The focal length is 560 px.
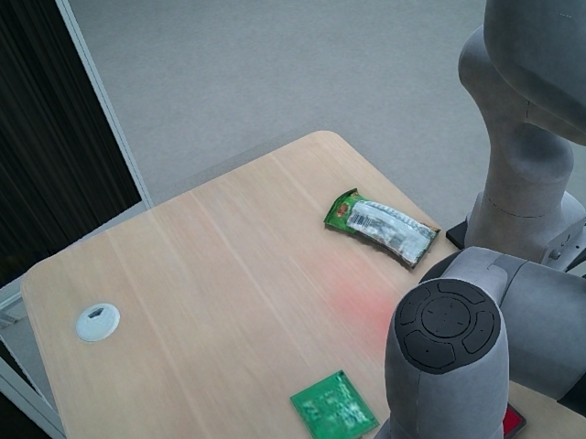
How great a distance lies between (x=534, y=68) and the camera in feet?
1.24

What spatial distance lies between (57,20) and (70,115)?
0.29m

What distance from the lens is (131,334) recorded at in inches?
36.84

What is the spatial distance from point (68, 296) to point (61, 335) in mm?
79

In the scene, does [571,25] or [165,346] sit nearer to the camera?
[571,25]

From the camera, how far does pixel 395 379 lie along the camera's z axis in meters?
0.39

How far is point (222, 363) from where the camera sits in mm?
882

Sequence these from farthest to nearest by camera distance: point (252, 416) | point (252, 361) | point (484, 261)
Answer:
point (252, 361) → point (252, 416) → point (484, 261)

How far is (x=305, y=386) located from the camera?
842 mm

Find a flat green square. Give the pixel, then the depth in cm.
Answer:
(323, 412), 80.4 cm

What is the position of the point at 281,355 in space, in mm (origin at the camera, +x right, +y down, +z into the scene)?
(-18, 212, 880)

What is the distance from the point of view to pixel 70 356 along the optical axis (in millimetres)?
920

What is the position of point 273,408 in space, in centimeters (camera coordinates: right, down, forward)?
(-2.9, 27.6, 82.4)

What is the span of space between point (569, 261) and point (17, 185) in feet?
5.06

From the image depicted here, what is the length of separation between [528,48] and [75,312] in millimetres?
851

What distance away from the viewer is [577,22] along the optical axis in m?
0.35

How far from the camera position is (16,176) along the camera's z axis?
1718mm

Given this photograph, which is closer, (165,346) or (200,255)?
(165,346)
